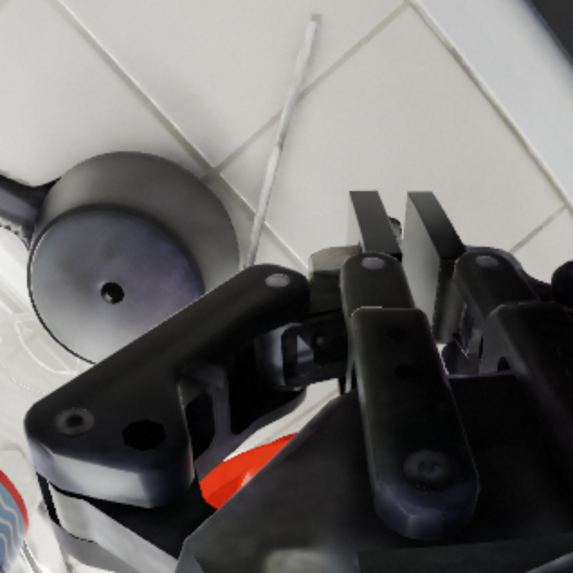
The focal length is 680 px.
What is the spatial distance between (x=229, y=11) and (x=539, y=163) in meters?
0.143

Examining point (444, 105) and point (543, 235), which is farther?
point (543, 235)

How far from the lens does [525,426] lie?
0.091 m

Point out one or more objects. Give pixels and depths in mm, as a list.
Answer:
- black measuring scoop (107, 215): 237 mm

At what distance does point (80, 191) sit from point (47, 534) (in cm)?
20.7

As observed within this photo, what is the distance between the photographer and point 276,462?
0.088 metres

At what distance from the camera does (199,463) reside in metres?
0.111

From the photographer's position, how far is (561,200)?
27.9 centimetres

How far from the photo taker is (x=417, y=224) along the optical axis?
0.157 metres

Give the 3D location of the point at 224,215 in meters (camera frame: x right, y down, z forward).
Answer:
(-0.025, -0.029, 0.275)

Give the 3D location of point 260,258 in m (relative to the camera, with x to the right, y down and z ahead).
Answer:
(-0.011, -0.012, 0.287)

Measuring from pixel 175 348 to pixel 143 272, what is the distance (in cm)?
14.6

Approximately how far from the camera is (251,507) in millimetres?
80

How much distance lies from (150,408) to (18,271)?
222 millimetres

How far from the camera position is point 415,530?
73 mm

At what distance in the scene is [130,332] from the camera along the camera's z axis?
0.255 m
